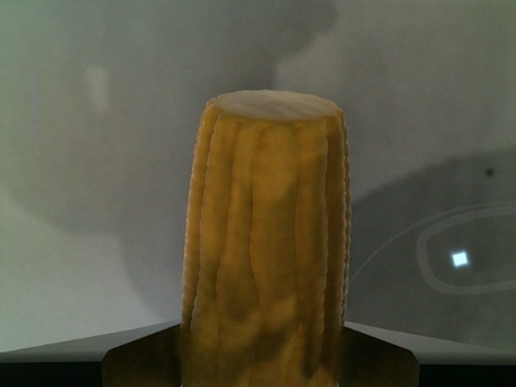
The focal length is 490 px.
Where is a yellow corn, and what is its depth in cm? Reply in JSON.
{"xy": [258, 160], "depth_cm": 11.6}
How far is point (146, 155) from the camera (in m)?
0.195
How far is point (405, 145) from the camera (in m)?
0.192
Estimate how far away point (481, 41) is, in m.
0.174
